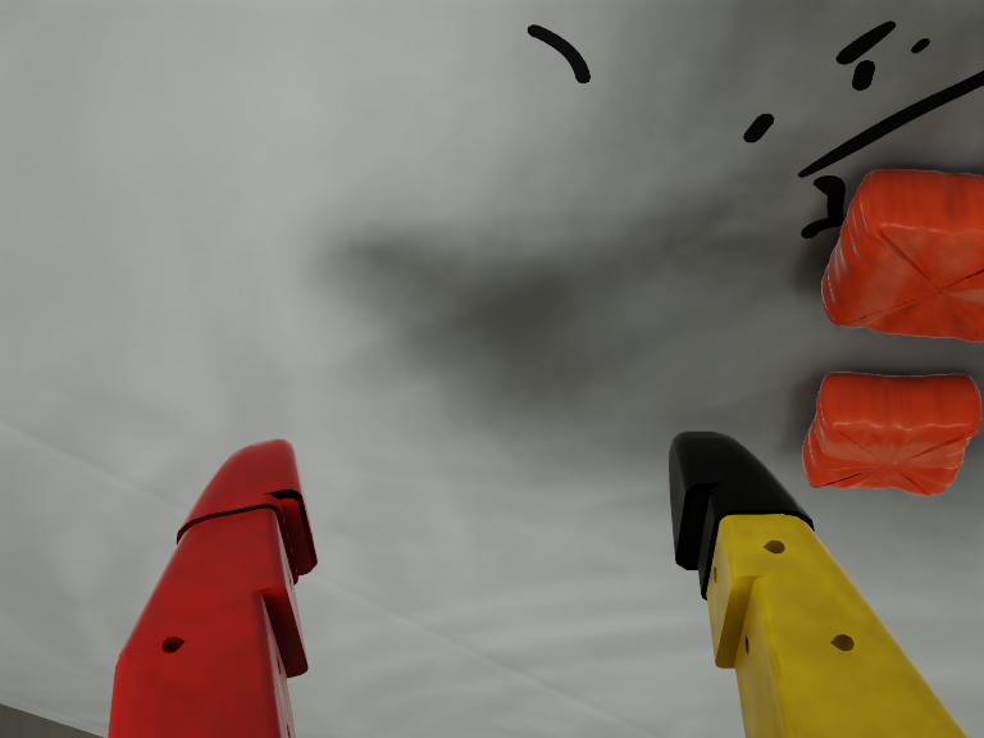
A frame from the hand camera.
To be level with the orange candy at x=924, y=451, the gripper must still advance 2.9 cm.
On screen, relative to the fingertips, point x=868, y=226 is higher.
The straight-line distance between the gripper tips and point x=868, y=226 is 4.4 cm.
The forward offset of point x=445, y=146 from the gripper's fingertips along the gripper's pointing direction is 3.7 cm.
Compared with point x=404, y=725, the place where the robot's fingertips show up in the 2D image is higher.
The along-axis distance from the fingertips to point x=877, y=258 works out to 2.4 cm.
